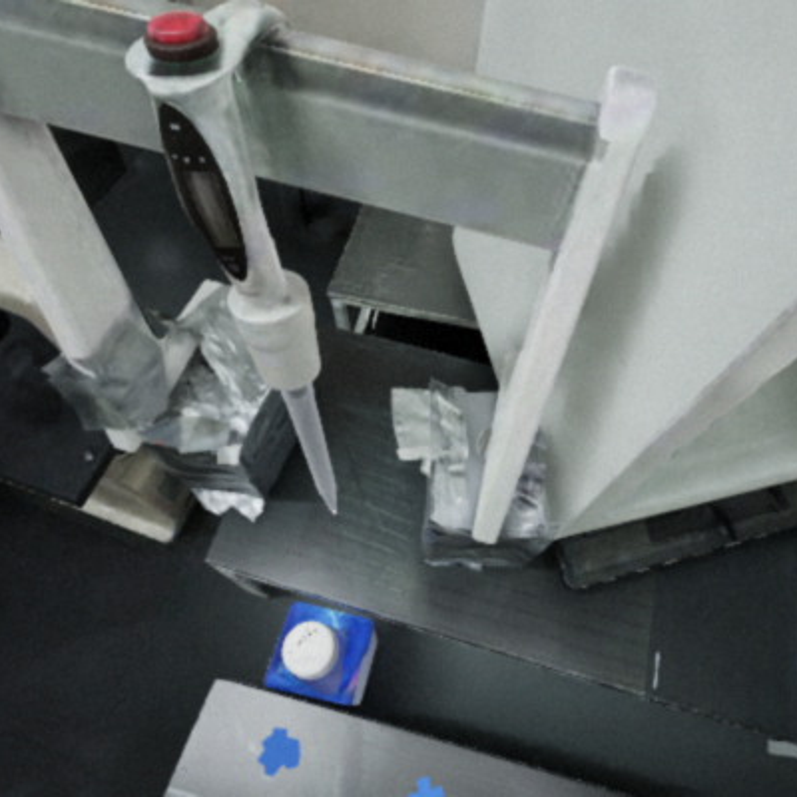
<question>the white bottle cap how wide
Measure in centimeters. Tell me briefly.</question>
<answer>4.1 cm, roughly.</answer>
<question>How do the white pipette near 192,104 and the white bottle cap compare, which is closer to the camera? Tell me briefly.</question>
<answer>That's the white pipette.</answer>
